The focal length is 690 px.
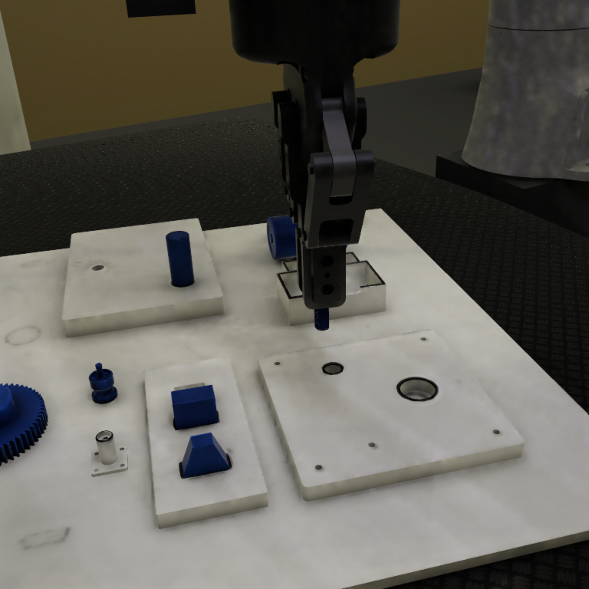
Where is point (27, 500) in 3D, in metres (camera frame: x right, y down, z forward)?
(-0.124, 0.096, 0.320)

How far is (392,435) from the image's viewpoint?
0.337 m

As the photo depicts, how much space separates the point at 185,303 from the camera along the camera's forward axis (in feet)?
1.501

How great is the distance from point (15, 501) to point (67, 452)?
0.036 m

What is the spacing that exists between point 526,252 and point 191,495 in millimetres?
358

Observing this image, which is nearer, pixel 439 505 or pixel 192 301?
pixel 439 505

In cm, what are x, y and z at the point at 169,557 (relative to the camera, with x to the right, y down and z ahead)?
(-5.2, 11.0, 28.8)

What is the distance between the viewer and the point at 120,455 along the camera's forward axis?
0.343 metres

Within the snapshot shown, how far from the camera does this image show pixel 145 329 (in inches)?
17.91

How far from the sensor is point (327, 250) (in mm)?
339

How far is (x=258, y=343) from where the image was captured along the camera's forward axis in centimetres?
43.3

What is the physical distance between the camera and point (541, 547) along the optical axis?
28.9 centimetres

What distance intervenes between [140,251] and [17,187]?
0.291 meters

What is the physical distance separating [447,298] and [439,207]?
0.630 ft

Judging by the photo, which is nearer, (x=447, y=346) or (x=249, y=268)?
(x=447, y=346)

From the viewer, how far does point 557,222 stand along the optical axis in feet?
2.389

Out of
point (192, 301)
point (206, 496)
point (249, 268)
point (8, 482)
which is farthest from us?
point (249, 268)
